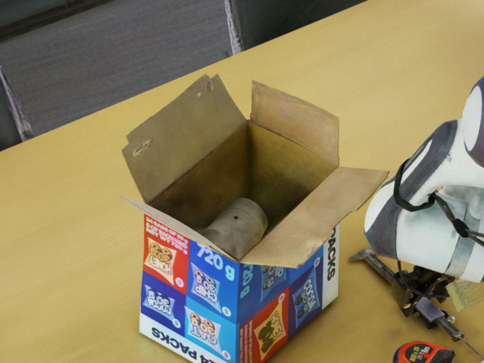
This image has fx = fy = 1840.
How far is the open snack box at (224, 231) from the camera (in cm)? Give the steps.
Actual size ≈ 38.2 cm
Opposite edges: (174, 351), (283, 92)
Size in pixels = sqrt((283 - 174)^2 + (351 - 92)^2) = 281 px
Distance from the camera = focal length * actual size / size in pixels = 1840 * 38.2 / 281 = 250.1 cm
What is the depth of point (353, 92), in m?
3.008
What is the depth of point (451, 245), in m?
2.264
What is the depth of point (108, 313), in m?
2.571
